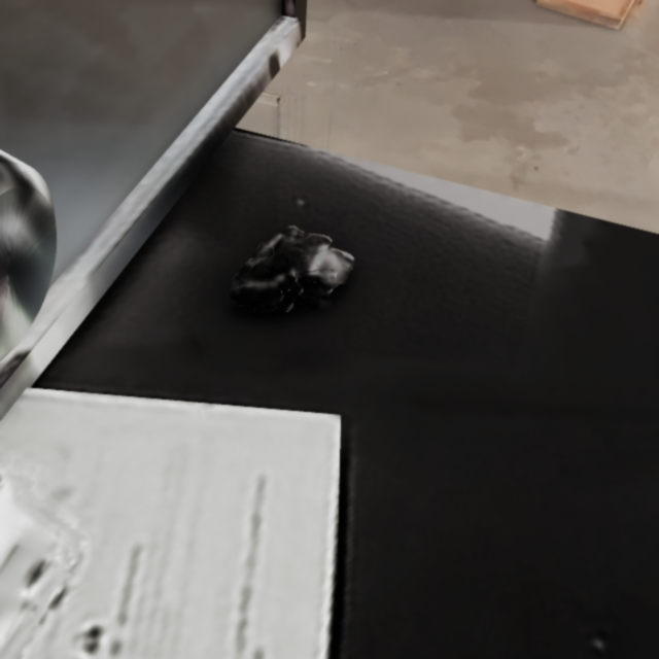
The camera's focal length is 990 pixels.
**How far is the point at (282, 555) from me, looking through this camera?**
Approximately 21.6 centimeters.

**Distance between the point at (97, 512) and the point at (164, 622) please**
Approximately 3.2 centimeters.

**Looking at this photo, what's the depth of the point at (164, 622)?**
Approximately 20.3 centimeters.

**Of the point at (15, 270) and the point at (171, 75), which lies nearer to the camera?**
The point at (15, 270).

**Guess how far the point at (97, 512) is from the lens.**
Approximately 22.1 centimeters.

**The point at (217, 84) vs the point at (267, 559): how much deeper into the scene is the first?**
Approximately 11.5 centimeters.

